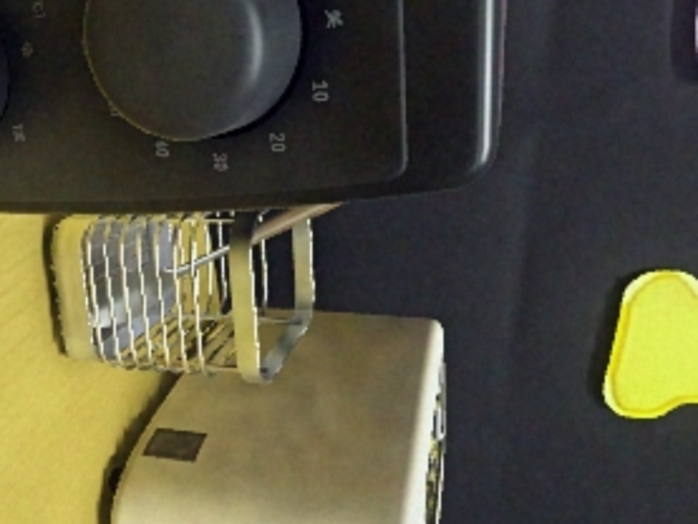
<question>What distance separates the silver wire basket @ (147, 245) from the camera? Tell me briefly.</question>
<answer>Estimated at 0.384 metres.</answer>
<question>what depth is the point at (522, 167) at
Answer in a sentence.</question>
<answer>I'd estimate 0.580 metres.</answer>
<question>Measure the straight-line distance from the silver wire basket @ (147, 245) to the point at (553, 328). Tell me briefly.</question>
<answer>Around 0.415 metres, point to point.</answer>
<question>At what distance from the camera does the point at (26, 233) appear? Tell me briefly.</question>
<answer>0.285 metres.</answer>
